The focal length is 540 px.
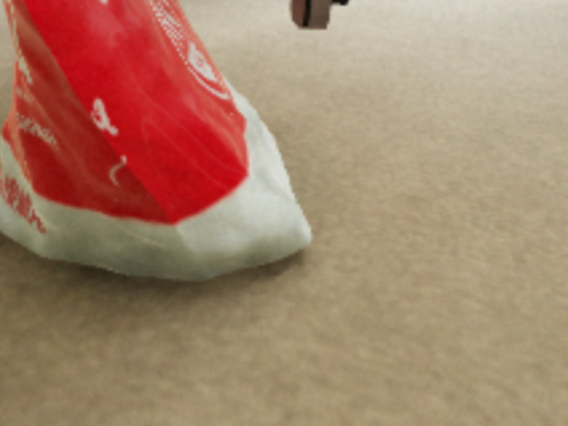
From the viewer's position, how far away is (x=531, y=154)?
7.80 inches

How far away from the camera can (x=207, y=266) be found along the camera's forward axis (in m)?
0.115

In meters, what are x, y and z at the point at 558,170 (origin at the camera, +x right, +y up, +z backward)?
(0.089, 0.016, -0.188)

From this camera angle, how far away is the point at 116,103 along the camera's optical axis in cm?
7.7

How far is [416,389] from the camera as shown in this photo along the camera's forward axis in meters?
0.099

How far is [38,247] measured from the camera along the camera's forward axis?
0.116 metres

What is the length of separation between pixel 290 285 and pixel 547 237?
7.3 cm

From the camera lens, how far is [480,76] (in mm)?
288

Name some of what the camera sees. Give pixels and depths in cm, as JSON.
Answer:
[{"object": "squashed red paper container", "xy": [100, 46], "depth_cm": 7.4}]

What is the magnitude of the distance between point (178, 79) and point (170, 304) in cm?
4.5

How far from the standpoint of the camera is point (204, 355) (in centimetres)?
10.0

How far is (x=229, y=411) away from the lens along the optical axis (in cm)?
9.0

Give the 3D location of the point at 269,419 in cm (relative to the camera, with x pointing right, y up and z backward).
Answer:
(-0.3, -3.1, -9.0)
